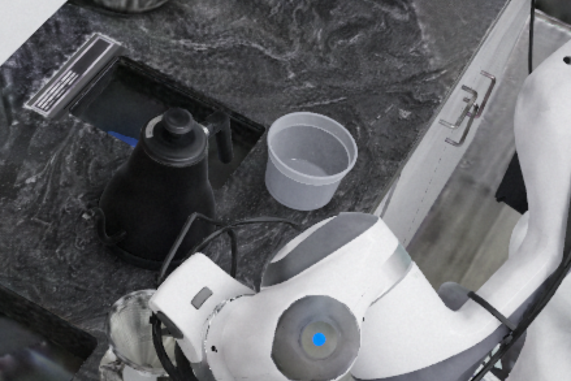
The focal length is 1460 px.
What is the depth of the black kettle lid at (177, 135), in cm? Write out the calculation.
True size ≈ 6.5 cm
Edges: (152, 156), (195, 121)
Size in pixels = √((195 − 152)² + (156 − 121)²) = 55 px
Depth = focal length × true size ÷ size in pixels = 1460 × 6.5 ÷ 55 = 172.5 cm
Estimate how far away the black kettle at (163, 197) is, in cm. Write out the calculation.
True size ≈ 22.0 cm
Edges: (119, 258), (226, 113)
Size in pixels = √((226 − 119)² + (258 − 113)²) = 180 px
Depth = focal length × true size ÷ size in pixels = 1460 × 22.0 ÷ 180 = 178.4 cm
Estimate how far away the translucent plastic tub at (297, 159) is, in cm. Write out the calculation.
True size ≈ 12.8 cm
Edges: (309, 210), (313, 113)
Size in pixels = √((313 − 309)² + (210 − 113)²) = 97 px
Depth = focal length × true size ÷ size in pixels = 1460 × 12.8 ÷ 97 = 192.7 cm
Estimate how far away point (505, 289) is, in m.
1.184
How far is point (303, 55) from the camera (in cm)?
208.9
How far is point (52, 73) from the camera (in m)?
1.989
